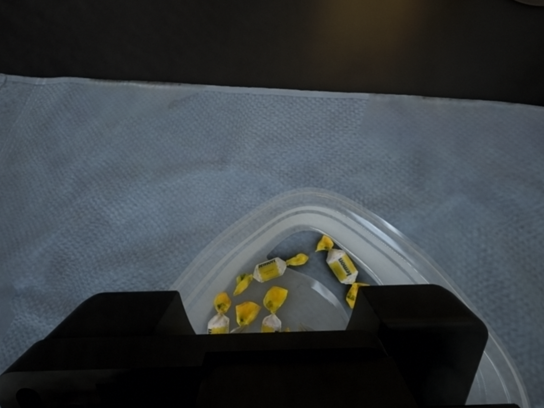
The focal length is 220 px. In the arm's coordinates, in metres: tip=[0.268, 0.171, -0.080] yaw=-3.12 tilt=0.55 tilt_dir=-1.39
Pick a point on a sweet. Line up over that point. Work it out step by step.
Sweet: pixel (269, 300)
Where the gripper would land: (275, 322)
Gap right in the image ≈ -0.005 m
Gap up in the image ≈ 0.013 m
Image right, in the arm's axes = (cos(yaw), sin(yaw)) = (cos(-3.12), sin(-3.12)) = (-1.000, -0.022)
Image up, in the arm's axes = (-sin(yaw), cos(yaw)) = (0.022, -1.000)
Move = gap right × image right + gap up × image up = -0.005 × (-1.000, -0.022) + 0.013 × (0.022, -1.000) = (0.005, -0.013) m
Target = tip + move = (0.268, 0.171) + (0.005, -0.013) = (0.273, 0.158) m
Distance to move = √(0.005² + (-0.013)²) = 0.014 m
Lined up already (within 0.02 m)? 0.014 < 0.02, so yes
